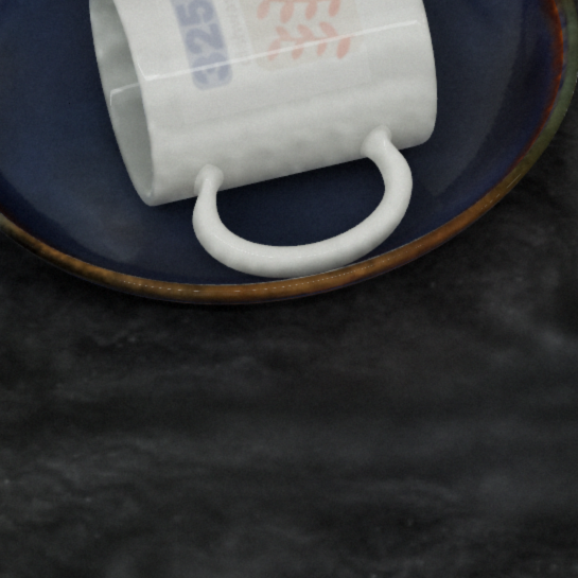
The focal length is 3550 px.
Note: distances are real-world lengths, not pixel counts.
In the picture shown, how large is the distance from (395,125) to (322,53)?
0.04m

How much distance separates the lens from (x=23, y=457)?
43.95 inches

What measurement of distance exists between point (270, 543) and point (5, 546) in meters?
0.08

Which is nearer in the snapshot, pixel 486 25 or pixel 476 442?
pixel 476 442

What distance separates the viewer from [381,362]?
3.744ft

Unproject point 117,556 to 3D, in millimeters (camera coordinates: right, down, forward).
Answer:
(-53, 82, 1090)

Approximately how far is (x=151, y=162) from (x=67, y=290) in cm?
5.4

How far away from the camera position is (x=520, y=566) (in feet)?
3.56

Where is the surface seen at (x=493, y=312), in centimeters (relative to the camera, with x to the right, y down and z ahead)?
(6.7, 0.8, 115.5)

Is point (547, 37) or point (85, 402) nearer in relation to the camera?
point (85, 402)

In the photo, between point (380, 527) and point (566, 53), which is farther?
point (566, 53)

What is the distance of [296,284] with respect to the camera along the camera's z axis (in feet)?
3.69

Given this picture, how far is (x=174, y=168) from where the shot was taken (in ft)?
3.71

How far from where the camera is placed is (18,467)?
3.654ft

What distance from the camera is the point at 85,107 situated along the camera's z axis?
120.8 cm

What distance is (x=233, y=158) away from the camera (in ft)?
3.73

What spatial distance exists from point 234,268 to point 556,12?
6.13 inches
